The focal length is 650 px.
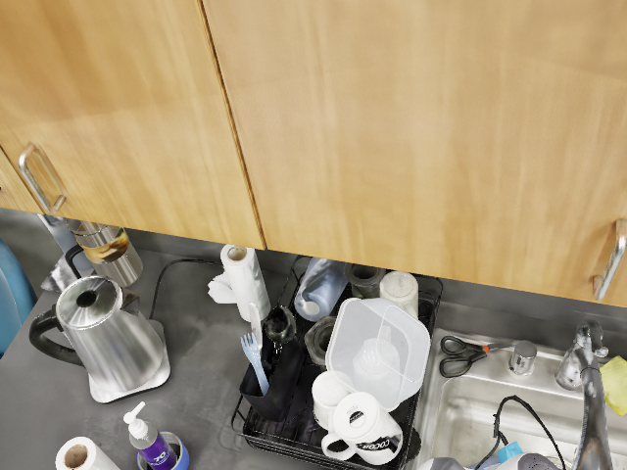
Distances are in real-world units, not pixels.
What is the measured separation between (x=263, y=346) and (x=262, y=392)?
8.3 centimetres

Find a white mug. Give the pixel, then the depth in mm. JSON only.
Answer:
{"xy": [355, 423], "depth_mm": 1055}

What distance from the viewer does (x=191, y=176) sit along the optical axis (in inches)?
30.54

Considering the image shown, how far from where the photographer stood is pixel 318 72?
0.603 m

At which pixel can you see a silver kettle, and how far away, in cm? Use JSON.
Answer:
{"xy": [108, 342], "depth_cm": 117.4}

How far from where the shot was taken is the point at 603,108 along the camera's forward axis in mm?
548

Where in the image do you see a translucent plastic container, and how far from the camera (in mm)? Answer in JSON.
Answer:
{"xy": [386, 369], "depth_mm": 1066}

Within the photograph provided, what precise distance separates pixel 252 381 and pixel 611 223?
714 millimetres

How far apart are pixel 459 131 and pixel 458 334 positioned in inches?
30.56

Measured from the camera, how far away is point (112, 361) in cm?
121.2

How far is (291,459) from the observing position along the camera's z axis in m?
1.190

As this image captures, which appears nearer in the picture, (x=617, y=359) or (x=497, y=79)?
(x=497, y=79)

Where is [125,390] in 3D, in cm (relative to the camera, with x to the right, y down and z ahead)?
(-37.3, 30.9, 128.5)

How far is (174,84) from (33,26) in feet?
0.500

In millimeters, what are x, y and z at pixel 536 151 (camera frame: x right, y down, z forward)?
(209, -78, 604)

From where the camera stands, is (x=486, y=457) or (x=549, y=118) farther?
(x=486, y=457)

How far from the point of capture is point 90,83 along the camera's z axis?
69.7cm

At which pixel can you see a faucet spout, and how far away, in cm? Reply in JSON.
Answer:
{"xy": [582, 370], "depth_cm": 105.6}

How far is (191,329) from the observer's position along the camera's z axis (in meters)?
1.391

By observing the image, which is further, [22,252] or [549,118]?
[22,252]

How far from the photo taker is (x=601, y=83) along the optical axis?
531mm
